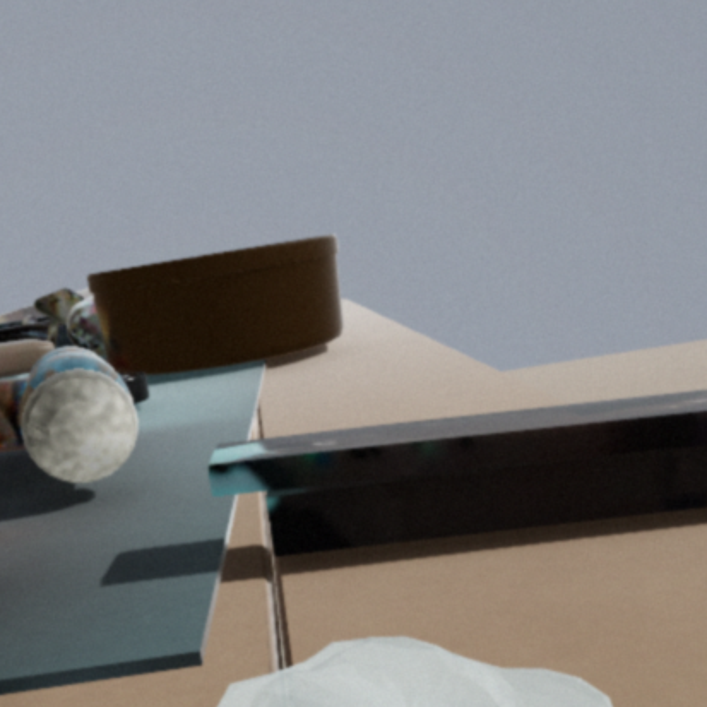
Prompt: Measured from the camera, is the brown round tub at column 197, row 310 farther than the black metal bar at column 324, row 512?
Response: yes

Prompt: How far is the brown round tub at column 197, row 310 located from the black metal bar at column 324, row 512? Round it.
Response: Going straight from the brown round tub at column 197, row 310 to the black metal bar at column 324, row 512 covers 10 inches.

Prompt: Let me know whether the spot at column 189, row 291 is farther from the camera than 30 inches.
Response: no

Prompt: What's the distance to the spot at column 201, row 463 from the camera position? Round it.
Response: From the viewpoint of this photo, the spot at column 201, row 463 is 9 inches away.

Prompt: Now find how far the spot at column 17, row 387 is from the spot at column 305, row 445. Round it.
Response: The distance from the spot at column 305, row 445 to the spot at column 17, row 387 is 4 inches.

Prompt: Can you estimate how far the spot at column 201, row 463 is from the spot at column 185, row 447? Round it.
Response: The spot at column 201, row 463 lies at a distance from the spot at column 185, row 447 of about 1 inch.

